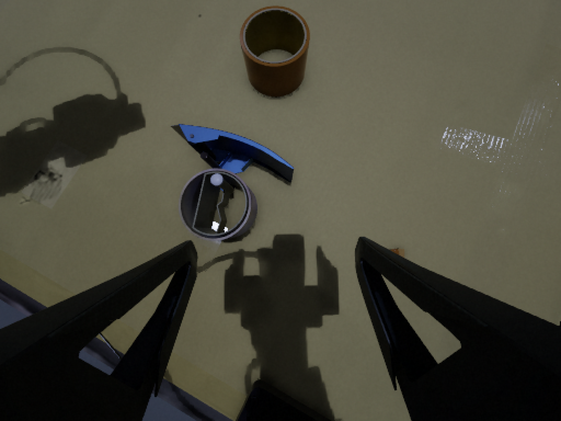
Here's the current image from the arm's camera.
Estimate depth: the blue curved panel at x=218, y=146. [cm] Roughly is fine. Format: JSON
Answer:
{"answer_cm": 24}
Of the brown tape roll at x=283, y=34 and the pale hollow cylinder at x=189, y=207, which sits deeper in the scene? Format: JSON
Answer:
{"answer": "brown tape roll"}
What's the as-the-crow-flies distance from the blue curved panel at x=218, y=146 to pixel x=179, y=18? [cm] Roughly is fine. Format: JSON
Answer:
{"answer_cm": 25}
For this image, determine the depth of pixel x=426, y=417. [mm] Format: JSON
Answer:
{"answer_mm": 57}
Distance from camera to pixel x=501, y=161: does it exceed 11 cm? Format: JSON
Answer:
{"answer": true}
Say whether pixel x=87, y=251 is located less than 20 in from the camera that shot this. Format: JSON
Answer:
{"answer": true}
